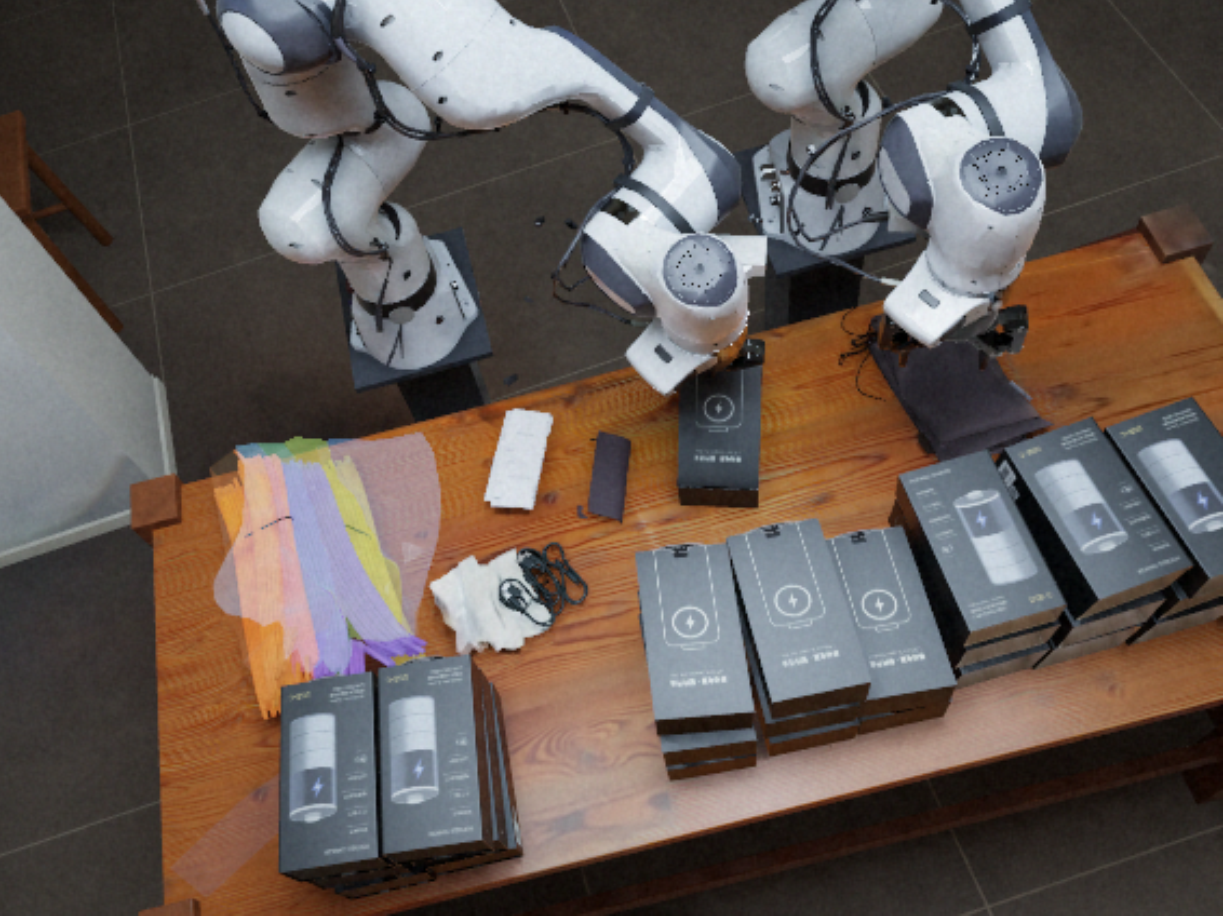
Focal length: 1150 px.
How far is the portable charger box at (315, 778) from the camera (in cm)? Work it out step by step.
Physical span ≈ 10.5 cm
Edges: (279, 782), (380, 772)
Span in pixels = √((380 - 279)² + (782 - 772)²) = 101 px
Distance from the camera = focal length · physical span / span in pixels = 1150 · 10.5 / 101 = 119.6 cm
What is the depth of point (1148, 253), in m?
1.527
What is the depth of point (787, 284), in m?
1.745
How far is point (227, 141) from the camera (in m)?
2.958
